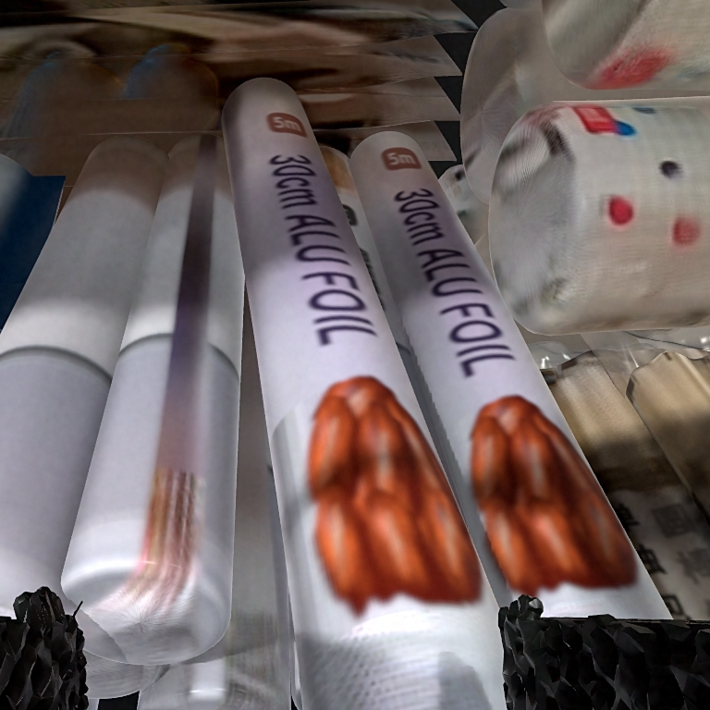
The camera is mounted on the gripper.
The sideways correction needed to align the end effector with the foil roll at column 418, row 562 is 2.3 cm right.
Distance from the claw tips to pixel column 397, row 627 is estimated at 2.6 cm.
The Euclidean distance from the gripper fingertips to pixel column 325, row 215 is 15.3 cm.
Only counting the approach direction, the foil roll at column 418, row 562 is forward of the fingertip plane by 2.8 cm.
